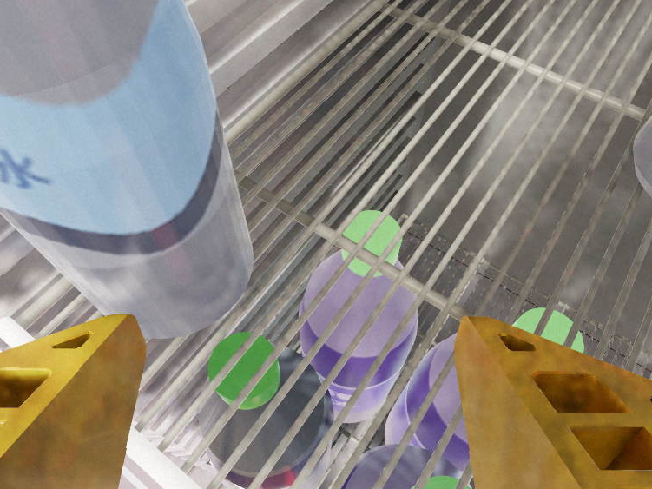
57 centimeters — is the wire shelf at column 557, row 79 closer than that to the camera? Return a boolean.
True
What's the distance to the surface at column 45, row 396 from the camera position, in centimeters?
Approximately 7.3 centimeters.
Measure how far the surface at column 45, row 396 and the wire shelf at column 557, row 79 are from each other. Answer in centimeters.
Close to 25.1 centimeters.
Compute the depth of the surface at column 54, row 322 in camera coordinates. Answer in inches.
It's 6.4 inches away.
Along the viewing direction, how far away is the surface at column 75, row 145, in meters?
Close to 0.079 meters.
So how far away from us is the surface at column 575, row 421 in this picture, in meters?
Roughly 0.068 meters from the viewpoint.
